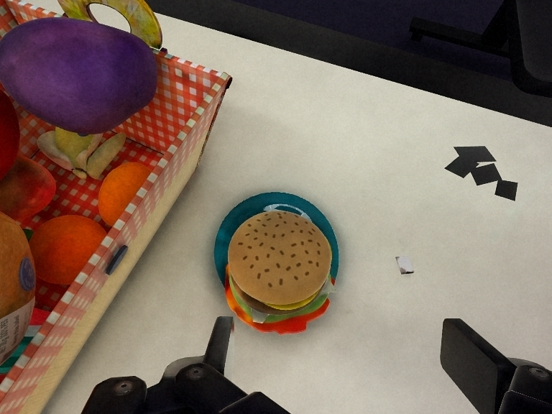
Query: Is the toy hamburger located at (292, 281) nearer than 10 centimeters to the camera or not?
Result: No.
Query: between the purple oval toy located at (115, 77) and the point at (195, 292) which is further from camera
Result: The point at (195, 292).
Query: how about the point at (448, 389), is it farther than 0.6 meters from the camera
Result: No.
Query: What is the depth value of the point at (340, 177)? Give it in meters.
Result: 0.332 meters.
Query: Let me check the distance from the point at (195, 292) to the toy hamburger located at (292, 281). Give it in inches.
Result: 3.9 inches.
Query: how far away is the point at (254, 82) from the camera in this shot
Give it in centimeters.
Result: 37.5 centimeters.
